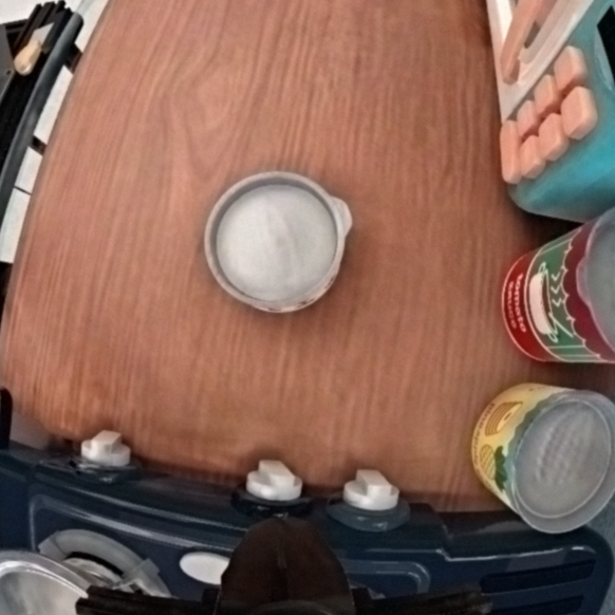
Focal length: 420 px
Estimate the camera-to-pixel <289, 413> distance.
21.6 cm.
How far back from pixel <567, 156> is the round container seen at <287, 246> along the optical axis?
5.7 cm.
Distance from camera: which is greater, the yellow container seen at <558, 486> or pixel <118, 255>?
Pixel <118, 255>.
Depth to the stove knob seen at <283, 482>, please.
18.5 cm.
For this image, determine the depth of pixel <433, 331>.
21.8 cm.
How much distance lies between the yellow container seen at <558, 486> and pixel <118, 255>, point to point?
26.4 cm.
